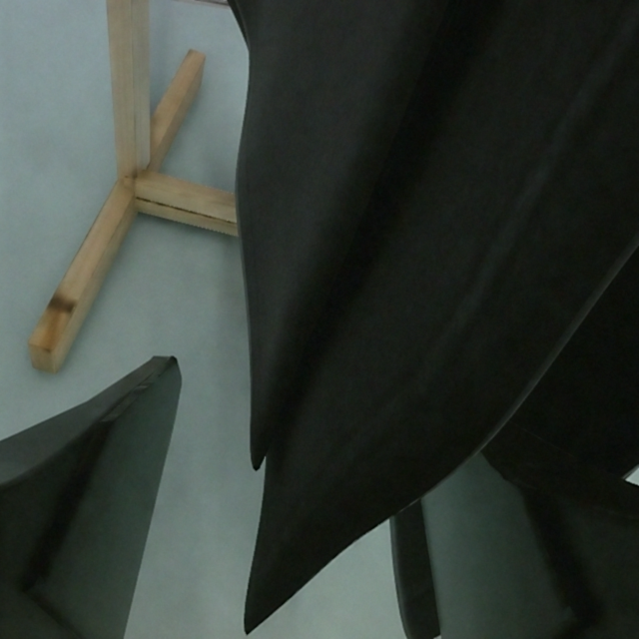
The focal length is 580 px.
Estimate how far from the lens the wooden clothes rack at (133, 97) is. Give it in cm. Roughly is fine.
30 cm or so.
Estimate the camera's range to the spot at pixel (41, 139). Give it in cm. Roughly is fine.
Estimated at 40 cm.
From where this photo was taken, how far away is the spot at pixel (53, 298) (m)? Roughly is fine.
It's roughly 0.30 m from the lens.
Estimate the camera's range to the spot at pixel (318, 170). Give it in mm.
97 mm, roughly.
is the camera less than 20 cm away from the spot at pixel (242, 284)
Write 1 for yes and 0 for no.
0
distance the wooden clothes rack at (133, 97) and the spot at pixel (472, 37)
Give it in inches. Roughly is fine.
Somewhere around 11 in.
